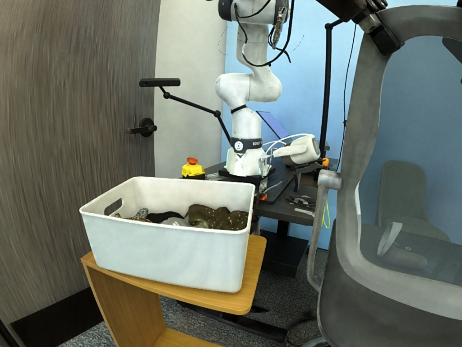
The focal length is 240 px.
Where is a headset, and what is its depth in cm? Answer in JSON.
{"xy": [302, 152], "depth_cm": 74.7}
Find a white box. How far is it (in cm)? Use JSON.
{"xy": [182, 249], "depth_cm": 43.7}
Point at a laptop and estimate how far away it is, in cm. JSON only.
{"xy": [279, 133], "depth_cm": 126.1}
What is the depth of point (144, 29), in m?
0.897
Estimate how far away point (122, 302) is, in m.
0.681
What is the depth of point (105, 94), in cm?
83.7
